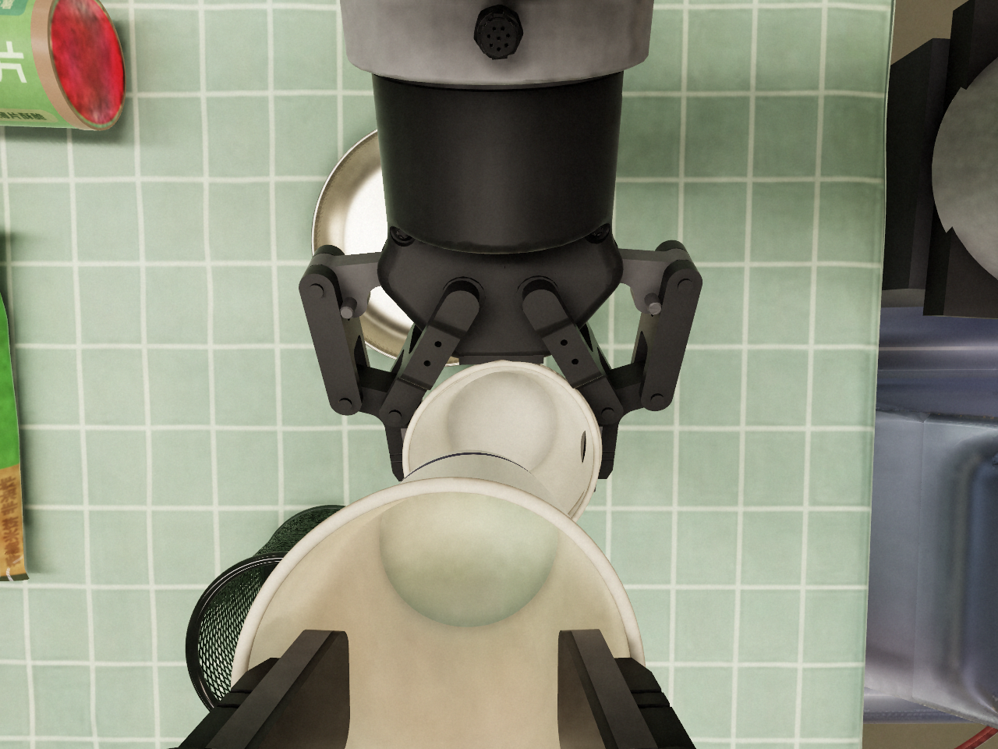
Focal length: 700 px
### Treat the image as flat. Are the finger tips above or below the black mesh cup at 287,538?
below

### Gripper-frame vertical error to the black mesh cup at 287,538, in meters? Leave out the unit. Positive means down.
0.049

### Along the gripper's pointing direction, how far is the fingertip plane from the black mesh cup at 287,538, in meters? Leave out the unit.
0.235

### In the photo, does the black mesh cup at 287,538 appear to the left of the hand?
yes

